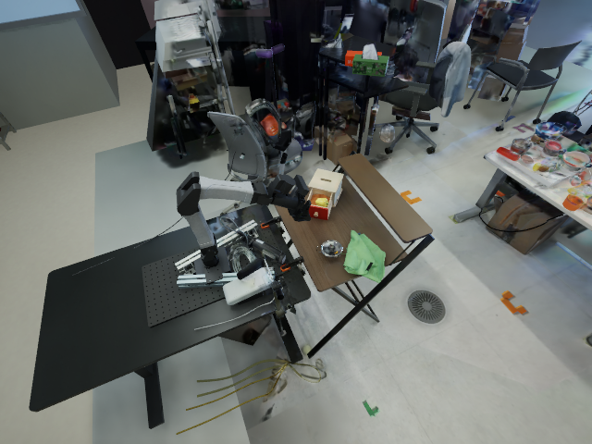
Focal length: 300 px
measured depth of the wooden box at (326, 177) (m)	1.60
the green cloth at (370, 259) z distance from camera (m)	1.36
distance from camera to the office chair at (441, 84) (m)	2.47
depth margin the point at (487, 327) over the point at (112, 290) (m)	0.56
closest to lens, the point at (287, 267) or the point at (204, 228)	point at (204, 228)
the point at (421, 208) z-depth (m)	2.53
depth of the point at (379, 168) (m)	2.89
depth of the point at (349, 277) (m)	1.33
